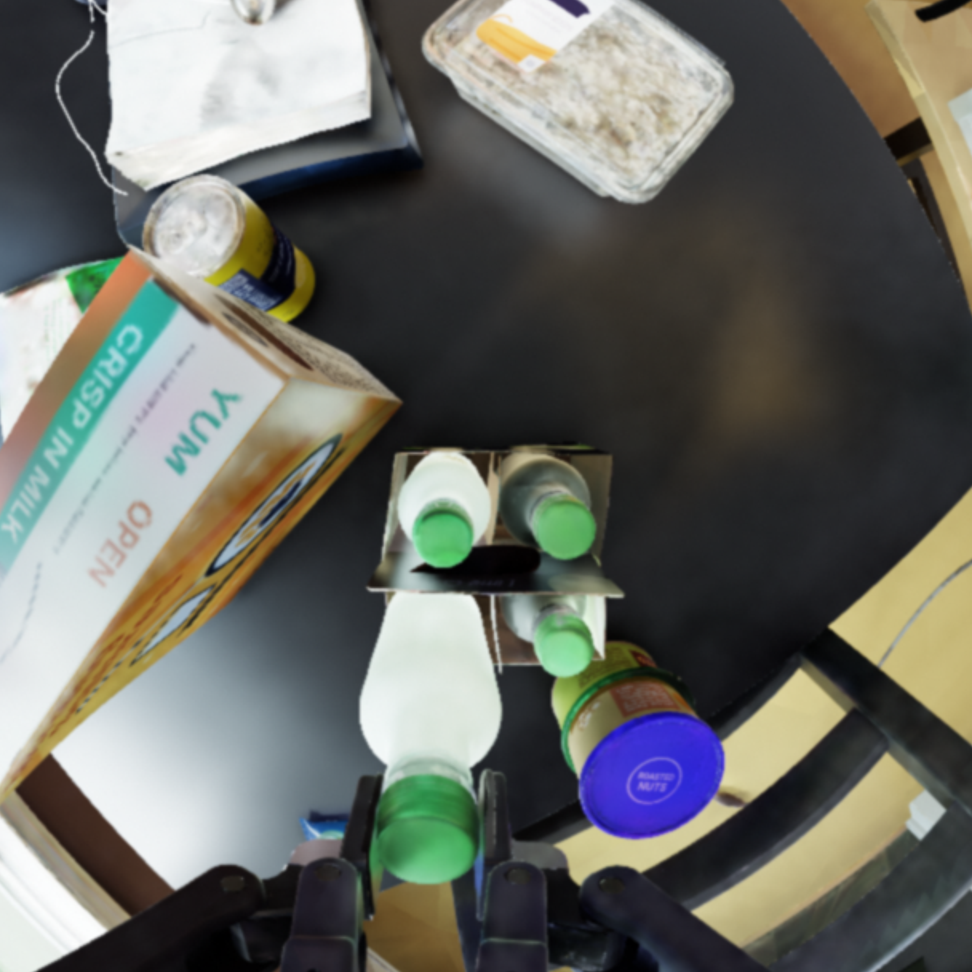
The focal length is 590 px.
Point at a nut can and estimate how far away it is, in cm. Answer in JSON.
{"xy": [619, 728], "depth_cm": 29.6}
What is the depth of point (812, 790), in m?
0.338
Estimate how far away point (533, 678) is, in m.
0.417
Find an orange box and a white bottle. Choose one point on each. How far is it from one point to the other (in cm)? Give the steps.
Orange box: at (215, 458), depth ≈ 11.1 cm
White bottle: at (416, 689), depth ≈ 17.4 cm
Difference in the image plane ≈ 8.0 cm
Depth difference = 17.4 - 11.1 = 6.3 cm
Distance = √(difference in the image plane² + depth difference²) = √(8.0² + 6.3²) = 10.2 cm
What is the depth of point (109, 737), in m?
0.424
